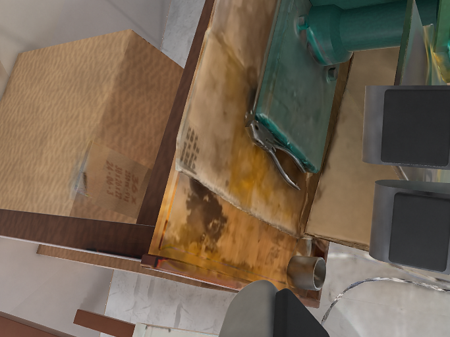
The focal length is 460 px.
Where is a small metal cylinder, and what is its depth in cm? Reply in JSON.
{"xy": [308, 274], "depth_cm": 86.0}
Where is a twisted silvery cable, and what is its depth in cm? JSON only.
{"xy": [407, 281], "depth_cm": 101.2}
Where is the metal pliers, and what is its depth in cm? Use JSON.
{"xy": [252, 128], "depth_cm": 71.6}
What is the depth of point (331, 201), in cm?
91.3
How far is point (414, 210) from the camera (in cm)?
12.6
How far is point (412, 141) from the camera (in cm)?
12.5
